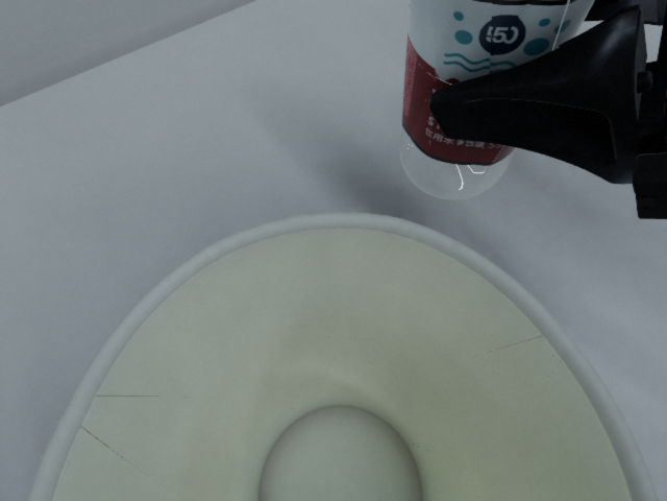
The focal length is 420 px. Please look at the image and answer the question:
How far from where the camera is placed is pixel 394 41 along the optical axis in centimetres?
34.8

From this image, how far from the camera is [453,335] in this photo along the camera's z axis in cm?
8.8

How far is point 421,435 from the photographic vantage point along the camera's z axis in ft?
0.44

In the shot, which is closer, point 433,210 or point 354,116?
point 433,210

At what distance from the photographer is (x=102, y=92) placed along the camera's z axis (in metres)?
0.33

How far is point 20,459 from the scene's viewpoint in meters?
0.20

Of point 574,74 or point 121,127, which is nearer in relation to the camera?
point 574,74

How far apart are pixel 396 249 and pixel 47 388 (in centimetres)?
22.1

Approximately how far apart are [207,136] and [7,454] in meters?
0.22

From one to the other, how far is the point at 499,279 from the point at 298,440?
0.11 metres

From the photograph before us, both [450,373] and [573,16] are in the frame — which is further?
[573,16]

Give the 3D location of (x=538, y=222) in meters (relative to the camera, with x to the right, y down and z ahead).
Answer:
(0.126, -0.017, 0.257)

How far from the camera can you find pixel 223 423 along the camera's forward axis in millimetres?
107

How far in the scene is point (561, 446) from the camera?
0.07 m

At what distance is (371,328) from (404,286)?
2.3 centimetres

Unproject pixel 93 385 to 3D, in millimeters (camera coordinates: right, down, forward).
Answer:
(-35, 20, 61)

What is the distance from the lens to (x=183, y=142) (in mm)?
297

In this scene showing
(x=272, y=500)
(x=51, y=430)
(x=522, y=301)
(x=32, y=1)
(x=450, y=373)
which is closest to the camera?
(x=522, y=301)

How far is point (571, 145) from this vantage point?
0.15m

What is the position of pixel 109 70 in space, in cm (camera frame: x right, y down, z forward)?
(-18.2, -14.6, 33.8)

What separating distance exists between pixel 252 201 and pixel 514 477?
0.22 metres

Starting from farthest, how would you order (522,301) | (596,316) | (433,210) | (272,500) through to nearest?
1. (433,210)
2. (596,316)
3. (272,500)
4. (522,301)

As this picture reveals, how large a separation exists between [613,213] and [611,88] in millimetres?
182
